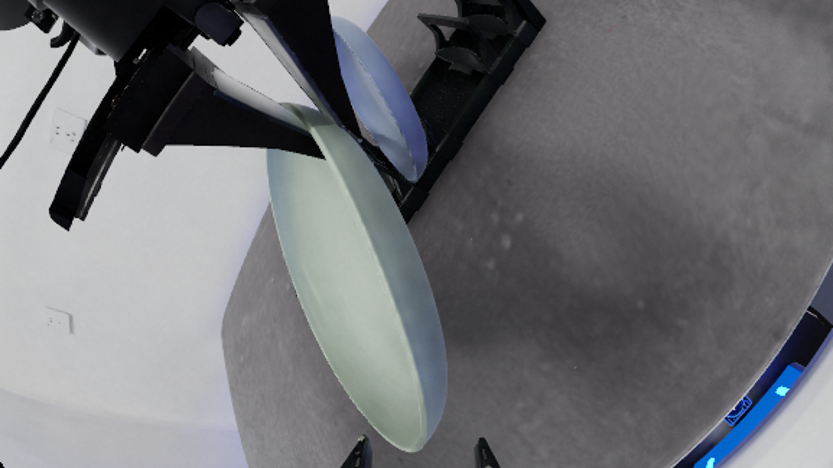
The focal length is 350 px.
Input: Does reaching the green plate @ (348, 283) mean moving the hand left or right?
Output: With respect to the fingers, the green plate @ (348, 283) is located on the left.
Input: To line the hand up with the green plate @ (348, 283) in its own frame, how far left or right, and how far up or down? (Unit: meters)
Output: The alignment correction needed for the green plate @ (348, 283) in the end effector's frame is 0.050 m to the left and 0.013 m down.
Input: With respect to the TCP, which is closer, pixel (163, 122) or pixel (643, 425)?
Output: Between pixel (163, 122) and pixel (643, 425), the end effector is closest to pixel (163, 122).
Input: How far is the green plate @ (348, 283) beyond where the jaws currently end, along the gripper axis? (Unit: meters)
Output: The fingertips would draw even with the green plate @ (348, 283) after a forward move of 0.117 m.
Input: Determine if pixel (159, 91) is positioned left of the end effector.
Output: Yes
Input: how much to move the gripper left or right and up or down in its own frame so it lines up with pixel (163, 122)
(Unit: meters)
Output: The in-plane displacement from the gripper axis to pixel (163, 122) amounts to 0.066 m to the left and 0.104 m up.
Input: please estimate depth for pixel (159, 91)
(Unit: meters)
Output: The z-distance from the camera to pixel (159, 91) is 0.069 m.
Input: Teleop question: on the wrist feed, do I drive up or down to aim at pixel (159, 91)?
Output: To point right at pixel (159, 91), the image-frame shift for the gripper is up.
